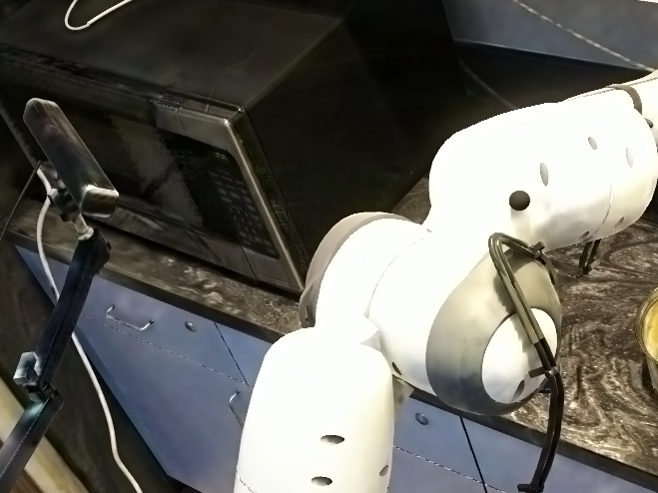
How far would I have to move to get from the spot at pixel (166, 112) to the spot at pixel (338, 333) in a straight line in mm? 880
How far apart, point to point, are the spot at pixel (250, 491) and the spot at pixel (460, 282) in mm? 205
How far from the spot at pixel (594, 343) is the spot at pixel (373, 295) in mm? 779
Find the depth of the spot at pixel (250, 491). Use mm. 792
Which is farther away in this picture, the spot at pixel (338, 333) or the spot at pixel (166, 112)? spot at pixel (166, 112)
What is the distance between the camera and the spot at pixel (460, 282) in mm? 762
Need depth of the spot at pixel (594, 343) from the camera. Use mm. 1511
From the camera, how far is the spot at pixel (373, 295) in mm? 809
